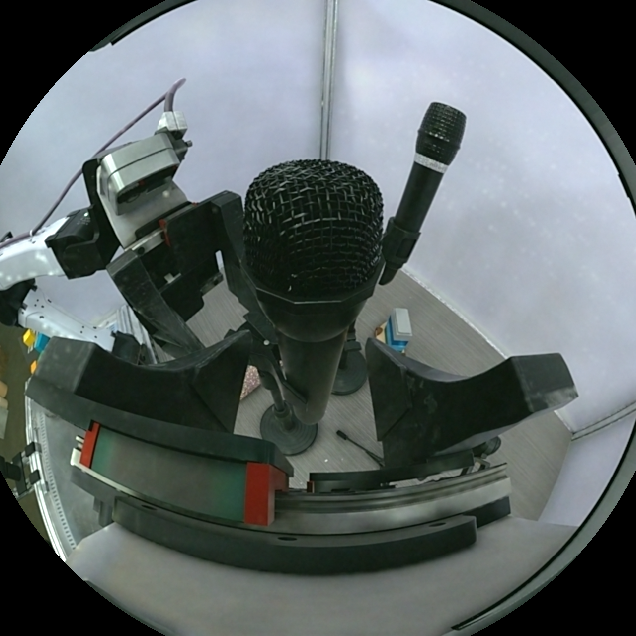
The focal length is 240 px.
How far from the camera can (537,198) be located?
305 millimetres

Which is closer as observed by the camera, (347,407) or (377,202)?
(377,202)

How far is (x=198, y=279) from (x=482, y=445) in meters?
0.281

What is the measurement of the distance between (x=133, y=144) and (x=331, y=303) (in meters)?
0.132

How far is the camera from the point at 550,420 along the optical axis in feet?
1.302

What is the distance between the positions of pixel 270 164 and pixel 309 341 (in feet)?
2.416

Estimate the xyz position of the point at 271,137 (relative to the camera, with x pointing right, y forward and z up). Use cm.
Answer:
(-13.6, 56.5, 52.9)

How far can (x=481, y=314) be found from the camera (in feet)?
1.881

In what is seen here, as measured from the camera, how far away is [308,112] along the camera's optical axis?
562mm

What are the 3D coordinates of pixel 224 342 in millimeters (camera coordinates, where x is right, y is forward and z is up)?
(-46, 113, -12)

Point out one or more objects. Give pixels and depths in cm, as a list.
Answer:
- black microphone (308, 218): 5.2 cm

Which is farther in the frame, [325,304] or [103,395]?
[325,304]

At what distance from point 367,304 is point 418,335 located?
0.149 metres

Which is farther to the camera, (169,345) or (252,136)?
(252,136)

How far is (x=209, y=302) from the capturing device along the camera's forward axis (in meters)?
0.603

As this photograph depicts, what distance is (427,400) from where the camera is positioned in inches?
2.76

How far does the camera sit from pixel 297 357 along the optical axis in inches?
4.24

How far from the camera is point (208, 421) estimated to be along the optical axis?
0.089 m
